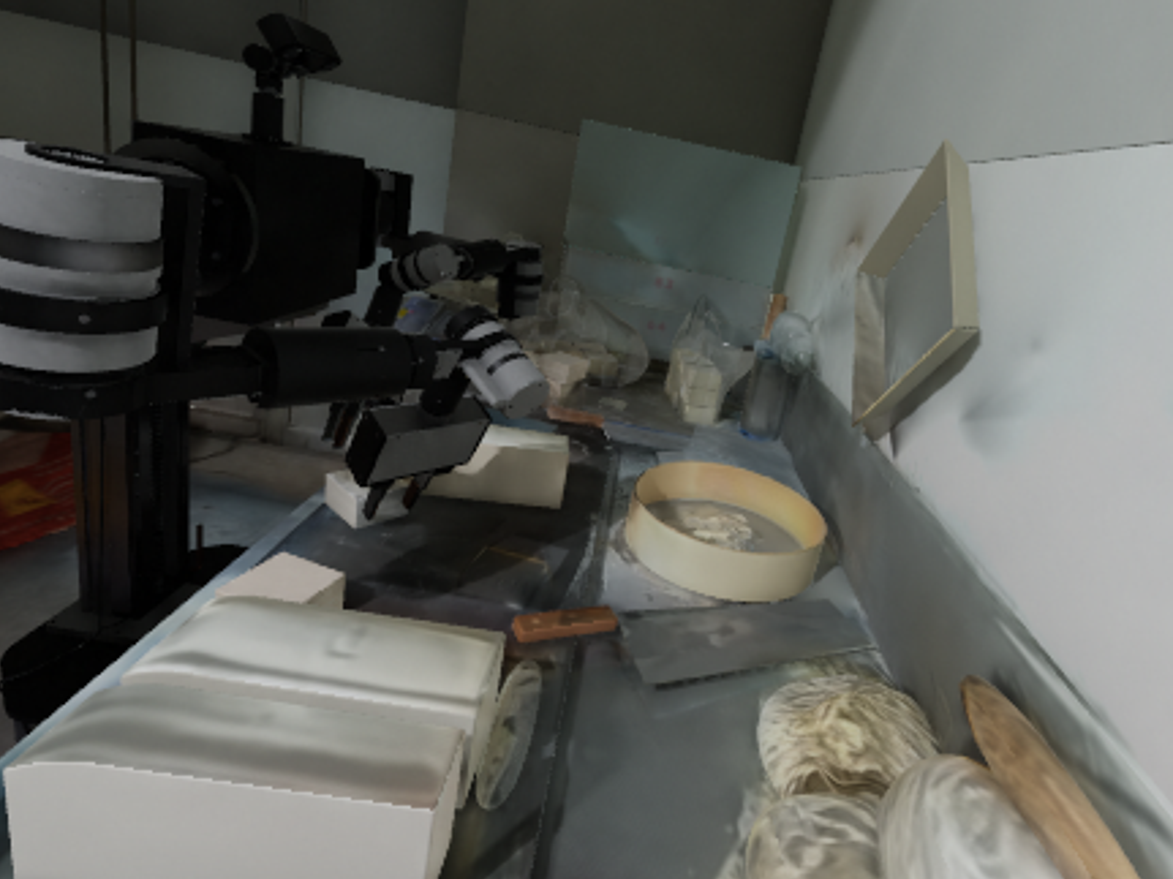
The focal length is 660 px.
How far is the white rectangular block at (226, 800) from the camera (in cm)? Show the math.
True span ~ 25.4 cm
Edges: (3, 772), (451, 829)
Span in pixels = sqrt((451 - 3)**2 + (829 - 772)**2) = 452 px
Distance = focal length * true span / span in pixels = 660 * 25.4 / 452 = 37.1 cm
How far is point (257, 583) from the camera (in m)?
0.628
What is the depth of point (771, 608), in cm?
86.5
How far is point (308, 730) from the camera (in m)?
0.424
